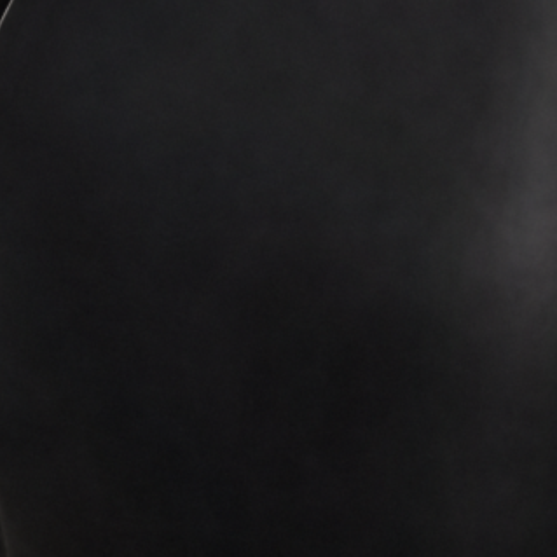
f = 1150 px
Going by depth from the camera, is the point at (334, 173) the nearer one relative to the point at (13, 533)? Return a boolean.
True

Going by depth from the camera, is the point at (37, 547) the nearer one relative to the point at (404, 135)? Return a boolean.
False

how far away is the point at (549, 137) from the camera in this shot
Measure in mm. Digits only.
83

Along the viewing direction, how far away is the point at (89, 191) (mm)? Digits only.
90

